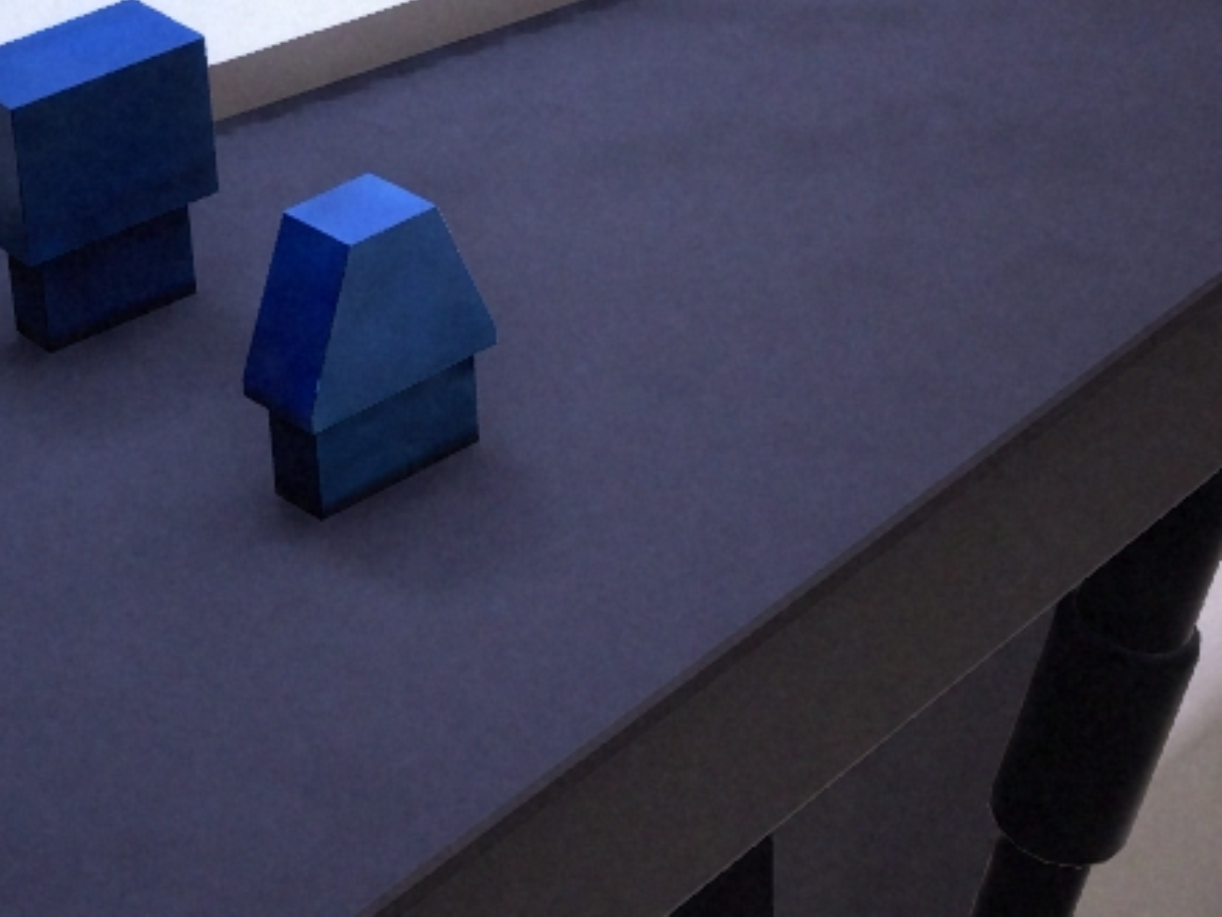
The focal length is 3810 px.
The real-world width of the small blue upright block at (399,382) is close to 0.022 m.
